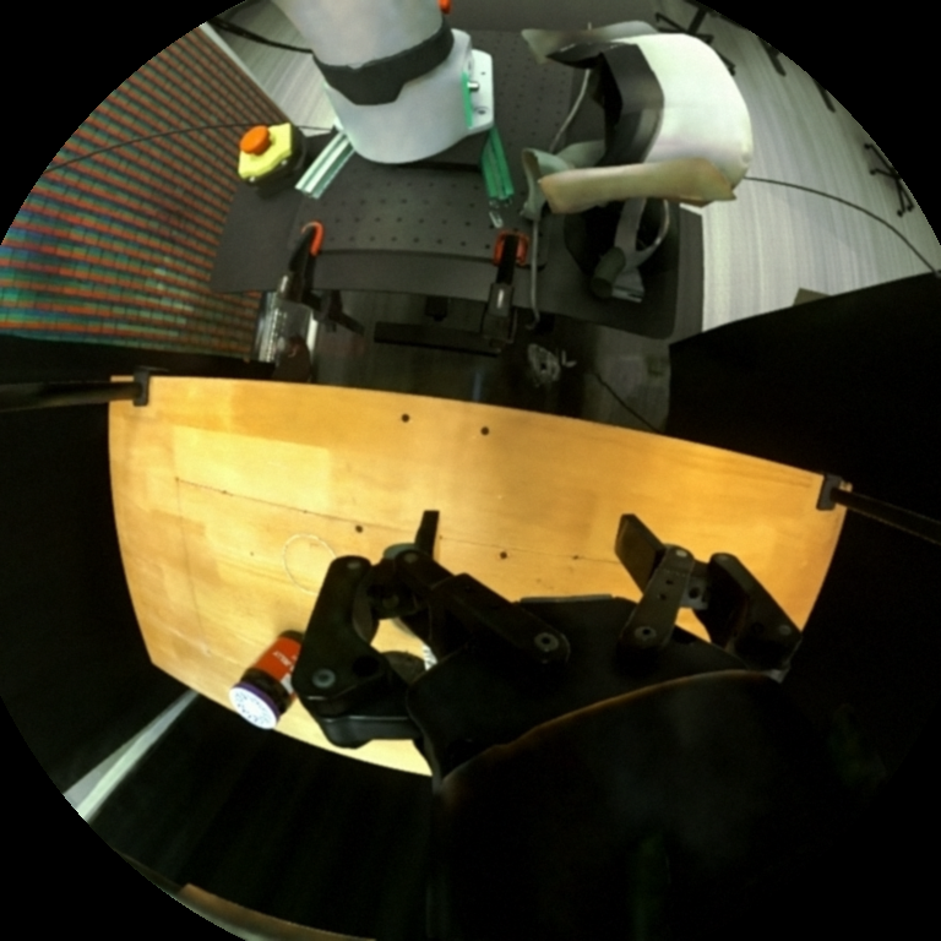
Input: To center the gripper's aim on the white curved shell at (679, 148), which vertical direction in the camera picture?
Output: Up
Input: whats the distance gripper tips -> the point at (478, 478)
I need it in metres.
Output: Roughly 0.185 m
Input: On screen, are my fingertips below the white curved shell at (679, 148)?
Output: Yes
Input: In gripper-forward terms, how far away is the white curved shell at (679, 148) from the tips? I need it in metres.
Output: Roughly 0.027 m
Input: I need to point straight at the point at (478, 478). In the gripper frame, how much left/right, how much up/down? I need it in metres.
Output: Left 0.018 m, down 0.041 m
